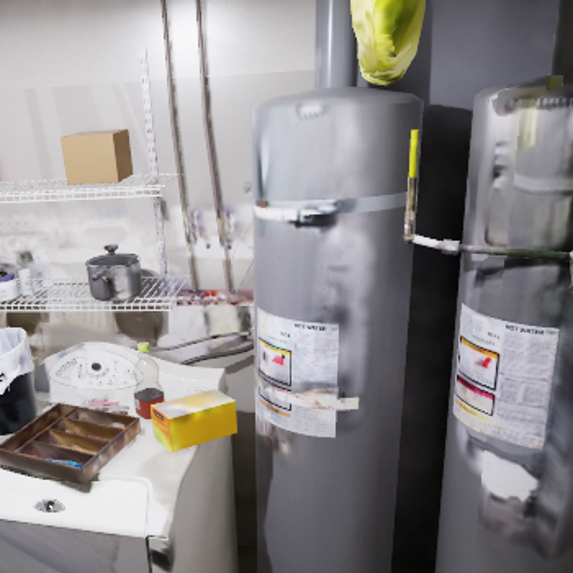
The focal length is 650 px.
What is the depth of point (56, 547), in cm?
176.2
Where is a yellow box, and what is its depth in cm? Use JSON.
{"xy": [174, 416], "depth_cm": 183.8}
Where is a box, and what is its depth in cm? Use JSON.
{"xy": [82, 149], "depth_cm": 213.5}
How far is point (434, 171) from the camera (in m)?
2.125
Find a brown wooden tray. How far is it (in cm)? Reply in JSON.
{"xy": [76, 428], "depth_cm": 198.4}
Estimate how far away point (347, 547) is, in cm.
209.6
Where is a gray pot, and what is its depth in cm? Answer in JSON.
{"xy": [105, 290], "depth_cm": 216.8}
